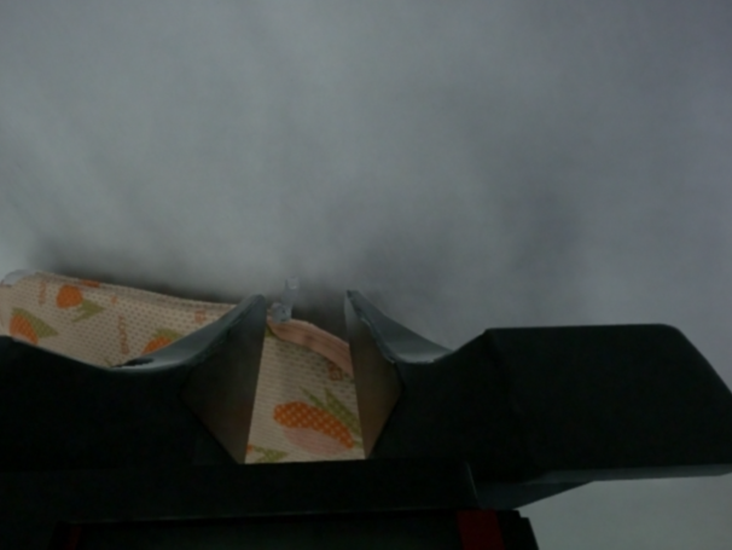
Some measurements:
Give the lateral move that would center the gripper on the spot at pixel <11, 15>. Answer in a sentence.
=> To be in line with the spot at pixel <11, 15>, the fingertips should slide 13.4 centimeters to the left.
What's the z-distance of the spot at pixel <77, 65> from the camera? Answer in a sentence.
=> The spot at pixel <77, 65> lies at roughly 16.5 centimeters from the camera.
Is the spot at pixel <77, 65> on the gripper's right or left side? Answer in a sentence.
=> To grasp the spot at pixel <77, 65>, the jaws have to slide left.
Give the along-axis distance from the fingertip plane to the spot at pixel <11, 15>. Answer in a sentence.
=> Along where the gripper points, the separation between its tips and the spot at pixel <11, 15> is 11.4 centimeters.
